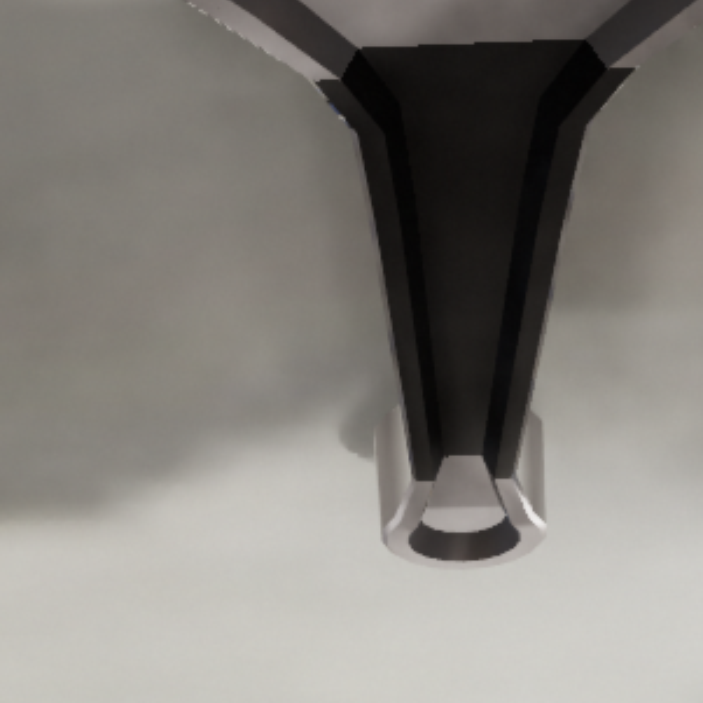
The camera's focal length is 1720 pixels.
Is it the case that pixel (437, 31) is closer to the camera than pixel (442, 265)?
[A] Yes
[B] No
[A]
From where this photo was taken, how far away is pixel (521, 514)?
[A] 17 inches
[B] 8 inches
[B]
Estimate the distance from the camera to pixel (510, 524).
[A] 8 inches
[B] 15 inches
[A]
